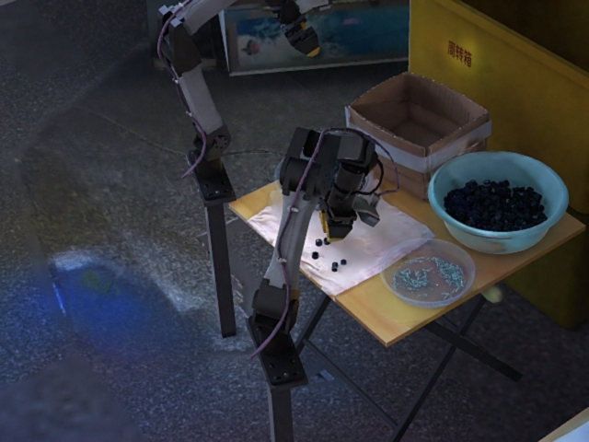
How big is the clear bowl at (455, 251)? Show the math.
Real size ≈ 20.9 cm
Edge pixels: (380, 273), (476, 273)
Apparent size = 476 − 380 = 96 px
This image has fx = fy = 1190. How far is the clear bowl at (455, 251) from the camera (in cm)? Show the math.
Distance from the camera = focal length × real size ÷ apparent size = 1190 × 20.9 ÷ 96 = 259.1 cm
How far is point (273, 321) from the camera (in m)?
2.407
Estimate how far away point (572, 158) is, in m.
2.923
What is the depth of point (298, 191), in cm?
234.3
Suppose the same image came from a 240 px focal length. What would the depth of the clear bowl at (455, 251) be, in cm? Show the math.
Distance from the camera = focal length × real size ÷ apparent size = 240 × 20.9 ÷ 96 = 52.2 cm
